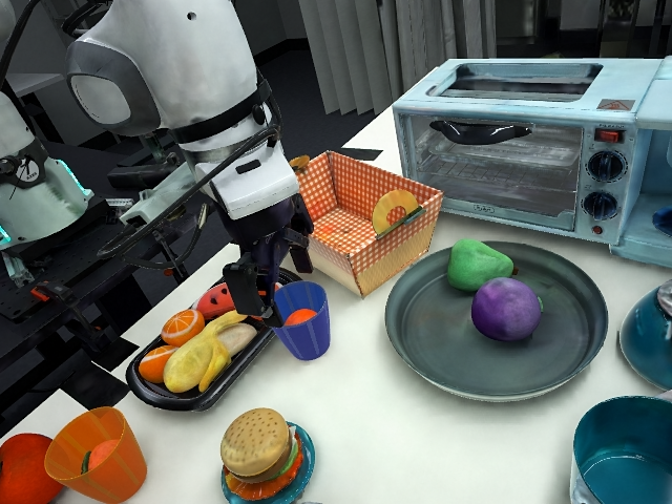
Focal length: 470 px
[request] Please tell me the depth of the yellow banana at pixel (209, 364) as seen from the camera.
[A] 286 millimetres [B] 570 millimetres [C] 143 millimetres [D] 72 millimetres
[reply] [B]
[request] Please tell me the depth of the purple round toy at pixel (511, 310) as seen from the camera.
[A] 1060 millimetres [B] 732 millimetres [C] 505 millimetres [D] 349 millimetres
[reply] [C]
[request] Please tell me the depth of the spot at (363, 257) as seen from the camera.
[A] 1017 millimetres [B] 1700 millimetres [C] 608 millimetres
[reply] [C]
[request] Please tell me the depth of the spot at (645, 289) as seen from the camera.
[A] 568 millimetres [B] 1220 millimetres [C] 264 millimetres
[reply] [A]
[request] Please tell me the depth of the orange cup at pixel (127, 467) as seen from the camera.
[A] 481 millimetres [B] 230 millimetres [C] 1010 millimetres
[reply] [A]
